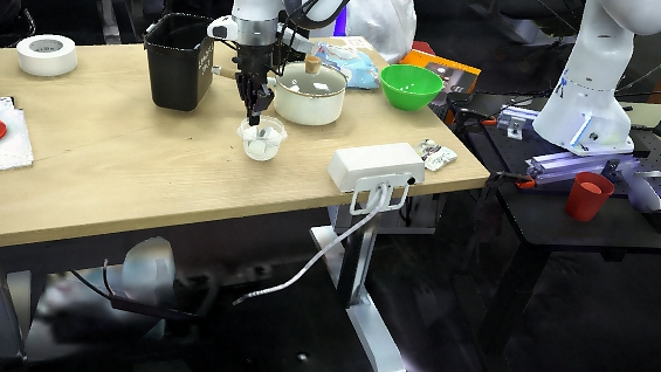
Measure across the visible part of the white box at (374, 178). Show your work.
True size ≈ 18.9 cm
Endpoints: (334, 183), (424, 173)
Size in pixels = sqrt((424 - 334)^2 + (183 - 173)^2) = 91 px
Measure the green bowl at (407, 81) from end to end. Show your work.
True size ≈ 15.3 cm
Endpoints: (382, 87), (442, 87)
Size in pixels = 442 - 382 = 60 px
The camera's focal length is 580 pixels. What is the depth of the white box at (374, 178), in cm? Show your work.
Distance = focal length * true size / size in pixels = 580 * 18.9 / 91 = 120.5 cm
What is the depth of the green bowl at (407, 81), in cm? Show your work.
Distance = focal length * true size / size in pixels = 580 * 15.3 / 60 = 147.9 cm
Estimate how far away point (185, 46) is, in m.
1.422
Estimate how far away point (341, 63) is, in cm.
148.3
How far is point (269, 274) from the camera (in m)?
1.990
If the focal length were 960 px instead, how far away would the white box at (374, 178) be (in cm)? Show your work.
Distance = focal length * true size / size in pixels = 960 * 18.9 / 91 = 199.4 cm
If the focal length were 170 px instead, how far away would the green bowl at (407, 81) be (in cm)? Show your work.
Distance = focal length * true size / size in pixels = 170 * 15.3 / 60 = 43.4 cm
